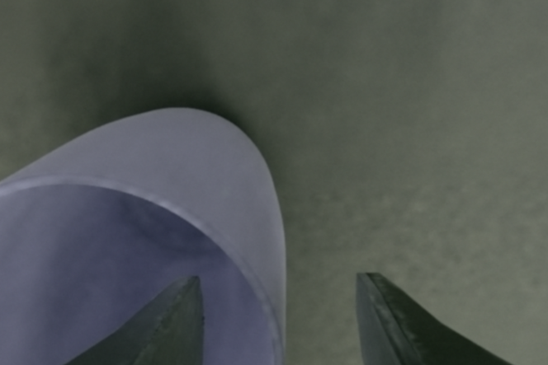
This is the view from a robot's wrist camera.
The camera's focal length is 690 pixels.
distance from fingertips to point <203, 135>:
5.2 cm.
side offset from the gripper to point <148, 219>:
Left: 4.2 cm.
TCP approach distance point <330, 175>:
8.0 cm.
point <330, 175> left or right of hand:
Right.
